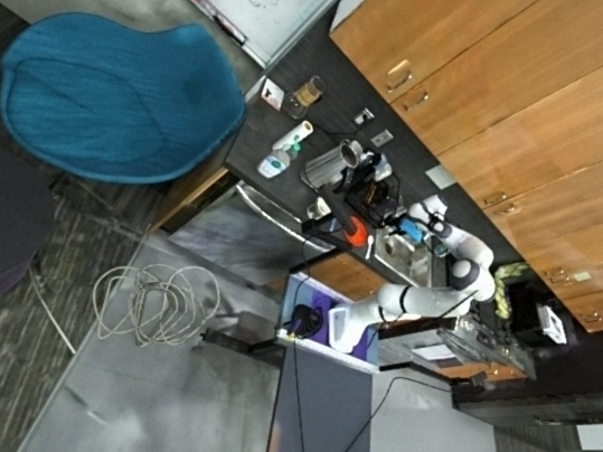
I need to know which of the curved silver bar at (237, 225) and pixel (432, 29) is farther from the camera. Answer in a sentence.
It would be the curved silver bar at (237, 225).
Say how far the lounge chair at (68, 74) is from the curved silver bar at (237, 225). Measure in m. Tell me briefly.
Roughly 0.92 metres in a straight line.
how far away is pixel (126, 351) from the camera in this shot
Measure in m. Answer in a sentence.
It's about 1.80 metres away.
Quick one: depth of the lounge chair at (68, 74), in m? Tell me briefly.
About 1.71 metres from the camera.
